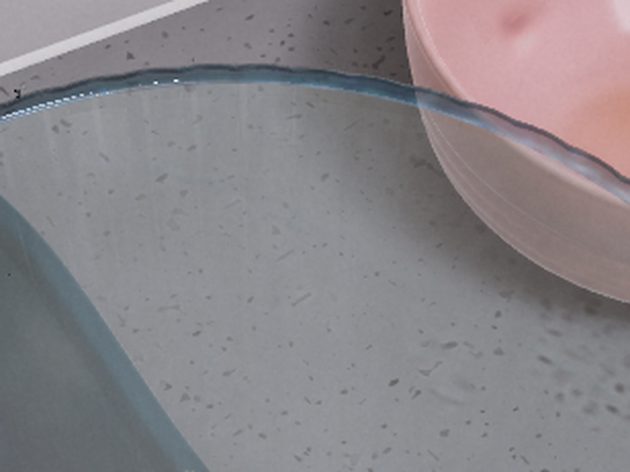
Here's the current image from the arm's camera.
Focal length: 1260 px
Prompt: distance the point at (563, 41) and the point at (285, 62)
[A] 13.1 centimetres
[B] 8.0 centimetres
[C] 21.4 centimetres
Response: [B] 8.0 centimetres

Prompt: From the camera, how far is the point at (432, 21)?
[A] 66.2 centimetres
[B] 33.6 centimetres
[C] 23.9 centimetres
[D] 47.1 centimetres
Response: [B] 33.6 centimetres

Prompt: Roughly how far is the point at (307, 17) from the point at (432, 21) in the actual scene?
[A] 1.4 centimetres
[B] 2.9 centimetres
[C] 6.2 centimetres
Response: [C] 6.2 centimetres

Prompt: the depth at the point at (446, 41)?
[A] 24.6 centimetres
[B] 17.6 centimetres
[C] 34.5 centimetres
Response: [C] 34.5 centimetres

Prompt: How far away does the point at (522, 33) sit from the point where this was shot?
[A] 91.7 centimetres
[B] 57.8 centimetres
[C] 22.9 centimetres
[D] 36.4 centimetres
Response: [D] 36.4 centimetres

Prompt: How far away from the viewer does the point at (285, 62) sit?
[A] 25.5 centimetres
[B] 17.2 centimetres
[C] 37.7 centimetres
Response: [C] 37.7 centimetres

